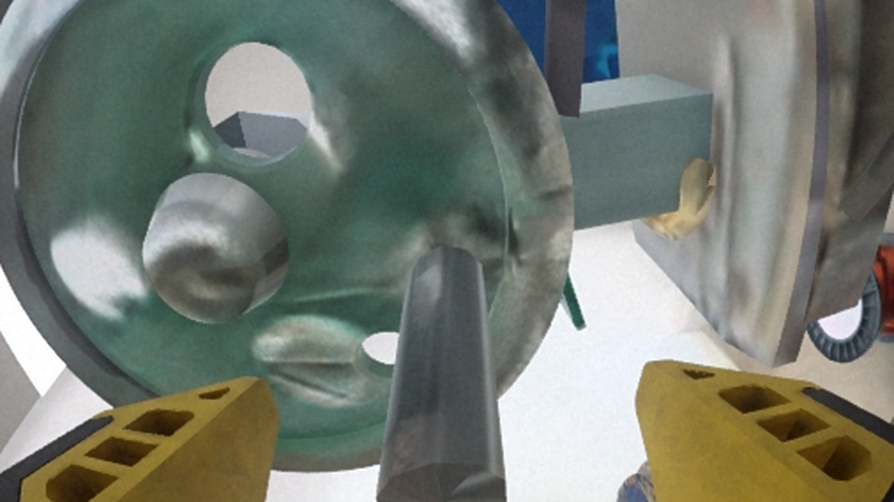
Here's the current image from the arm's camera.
Question: to point at pixel <322, 66> how must the gripper move in left right and up down
Report lengths in cm.
Answer: 3.8 cm to the left, 6.1 cm up.

Question: Which is closer to the gripper's jaws: pixel <16, 128>, or pixel <682, 202>?
Answer: Pixel <682, 202>.

Question: By how much should the gripper move forward to bring its tips level with pixel <322, 66>? Report lengths in cm.
Answer: 6.3 cm.

